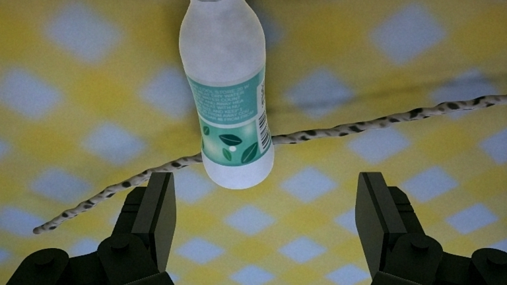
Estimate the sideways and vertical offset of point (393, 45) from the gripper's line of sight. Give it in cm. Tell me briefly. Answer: 6.5 centimeters to the right and 2.4 centimeters up, roughly.
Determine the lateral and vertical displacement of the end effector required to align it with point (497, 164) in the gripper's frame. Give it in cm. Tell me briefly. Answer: Shift 14.7 centimeters to the right and 6.2 centimeters down.
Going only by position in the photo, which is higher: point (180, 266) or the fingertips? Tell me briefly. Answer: In the photo, the fingertips appear higher than point (180, 266).
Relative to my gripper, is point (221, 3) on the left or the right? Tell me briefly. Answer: Easy: left.
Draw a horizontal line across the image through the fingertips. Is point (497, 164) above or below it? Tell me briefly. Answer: In the image, point (497, 164) is above the fingertips.
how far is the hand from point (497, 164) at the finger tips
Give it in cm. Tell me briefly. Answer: Looks like 20.6 centimeters.
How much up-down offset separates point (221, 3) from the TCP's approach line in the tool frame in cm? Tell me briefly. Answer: 5.4 centimeters up in the wrist view.
